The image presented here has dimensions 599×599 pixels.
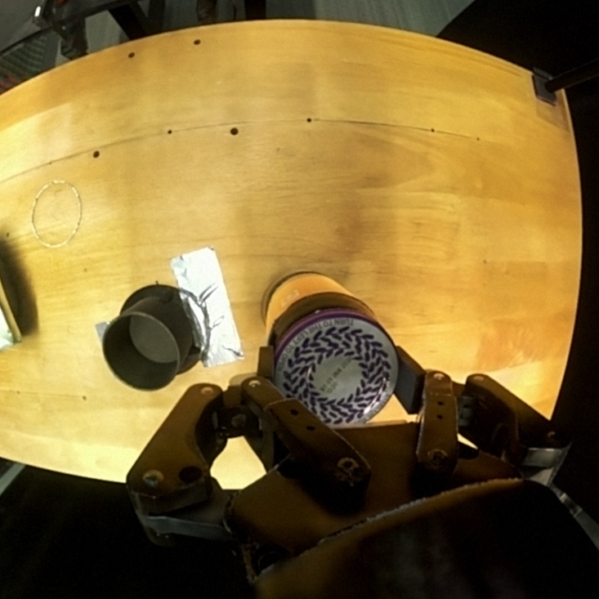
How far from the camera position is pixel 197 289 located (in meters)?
0.312

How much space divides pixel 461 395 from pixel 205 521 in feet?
0.354

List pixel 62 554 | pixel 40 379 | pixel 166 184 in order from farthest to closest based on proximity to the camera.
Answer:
pixel 62 554 > pixel 40 379 > pixel 166 184

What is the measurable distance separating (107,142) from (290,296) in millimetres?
278

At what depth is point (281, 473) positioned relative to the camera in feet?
0.260

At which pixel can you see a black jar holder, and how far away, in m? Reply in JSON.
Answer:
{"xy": [156, 359], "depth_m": 0.318}

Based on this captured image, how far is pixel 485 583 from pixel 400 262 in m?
0.328

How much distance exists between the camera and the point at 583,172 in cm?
33.9

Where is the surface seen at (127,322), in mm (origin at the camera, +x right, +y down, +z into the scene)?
(-184, 24, 297)

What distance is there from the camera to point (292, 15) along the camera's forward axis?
962 millimetres

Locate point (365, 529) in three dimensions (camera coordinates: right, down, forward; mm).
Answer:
(10, 32, 35)

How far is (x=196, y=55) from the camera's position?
25.9 centimetres

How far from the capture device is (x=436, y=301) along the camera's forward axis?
342mm

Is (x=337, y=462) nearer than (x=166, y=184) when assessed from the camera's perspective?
Yes

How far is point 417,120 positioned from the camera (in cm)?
29.9

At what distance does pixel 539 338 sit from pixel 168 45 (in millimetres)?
628

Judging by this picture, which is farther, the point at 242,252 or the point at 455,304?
the point at 455,304

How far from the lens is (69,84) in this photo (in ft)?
0.796
